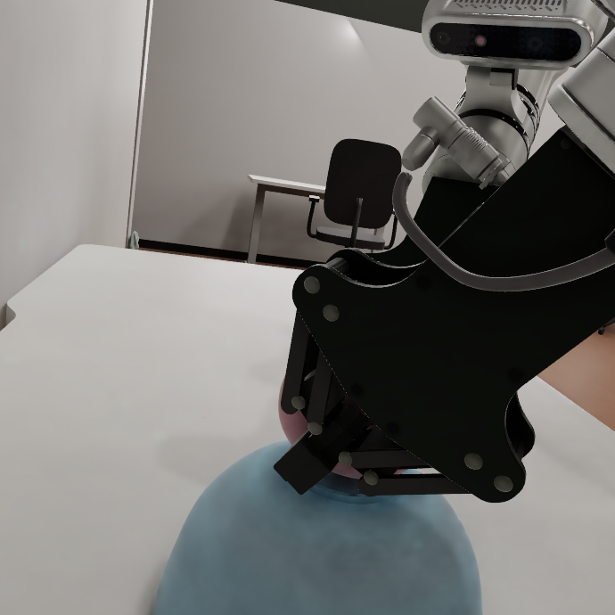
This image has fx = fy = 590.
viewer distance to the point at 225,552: 0.23 metres
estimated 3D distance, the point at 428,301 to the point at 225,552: 0.13 metres
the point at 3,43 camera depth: 0.55 metres
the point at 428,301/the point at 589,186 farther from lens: The point at 428,301
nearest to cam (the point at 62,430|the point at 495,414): The point at 495,414
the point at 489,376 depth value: 0.16 metres
